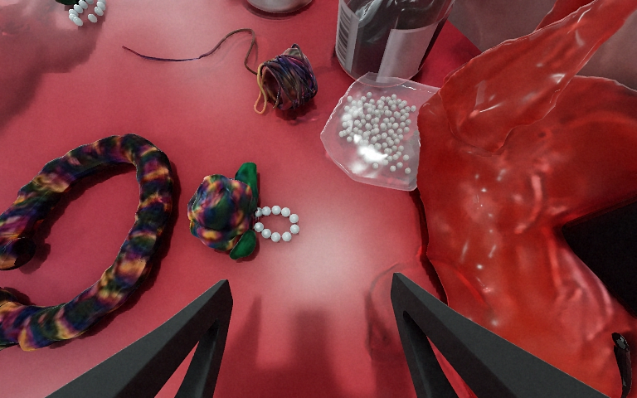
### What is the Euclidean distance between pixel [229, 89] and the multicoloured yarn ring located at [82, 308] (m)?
0.195

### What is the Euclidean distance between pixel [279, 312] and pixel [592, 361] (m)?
0.202

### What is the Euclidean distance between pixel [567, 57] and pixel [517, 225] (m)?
0.088

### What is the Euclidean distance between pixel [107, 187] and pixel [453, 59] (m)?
0.329

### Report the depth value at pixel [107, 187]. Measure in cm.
19.6

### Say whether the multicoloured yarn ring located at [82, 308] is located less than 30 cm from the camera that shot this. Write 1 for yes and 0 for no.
1

